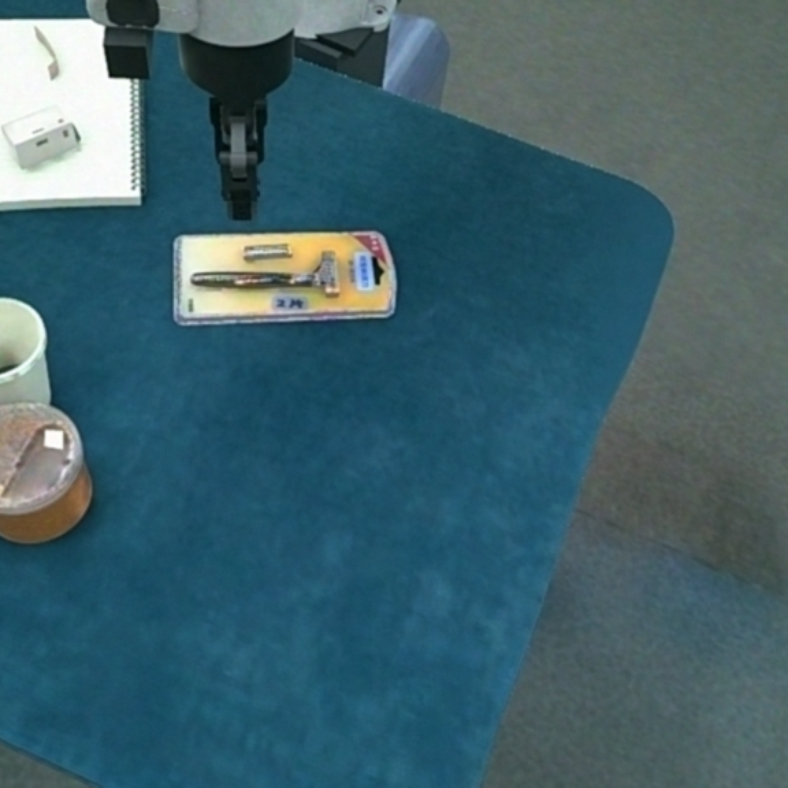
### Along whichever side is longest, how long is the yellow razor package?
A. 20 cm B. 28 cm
A. 20 cm

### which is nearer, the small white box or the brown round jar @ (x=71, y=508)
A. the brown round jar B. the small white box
A. the brown round jar

